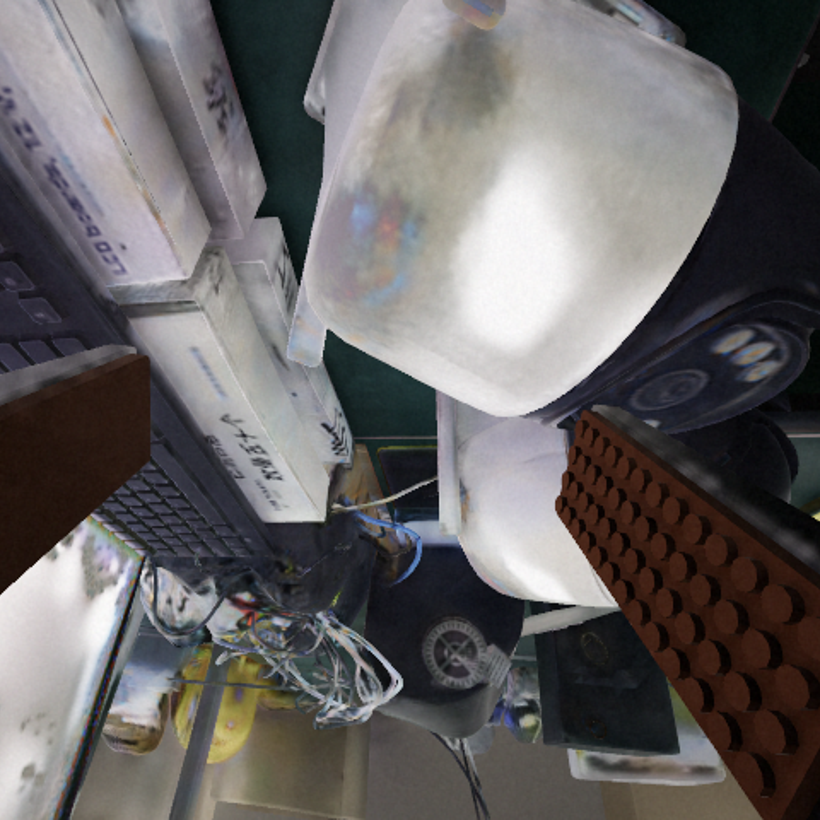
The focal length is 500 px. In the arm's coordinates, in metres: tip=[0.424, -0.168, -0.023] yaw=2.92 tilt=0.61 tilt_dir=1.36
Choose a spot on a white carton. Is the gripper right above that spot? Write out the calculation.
White carton: pixel (79, 70)
Spot straight below the gripper: (373, 294)
Offset right in the image ≈ -0.106 m
Offset up in the image ≈ 0.012 m
Image right, in the arm's axes = (cos(yaw), sin(yaw)) = (cos(2.92), sin(2.92)) = (-0.976, 0.220)
Image up, in the arm's axes = (-sin(yaw), cos(yaw)) = (-0.220, -0.976)
Move = offset right * image right + offset up * image up = -0.106 * (-0.976, 0.220) + 0.012 * (-0.220, -0.976) = (0.101, -0.035) m
New position = tip + move = (0.424, -0.168) + (0.101, -0.035) = (0.525, -0.203) m
Distance to move = sqrt(0.101^2 + (-0.035)^2) = 0.107 m
Lined up (within 0.02 m)? 0.107 >= 0.02, so no
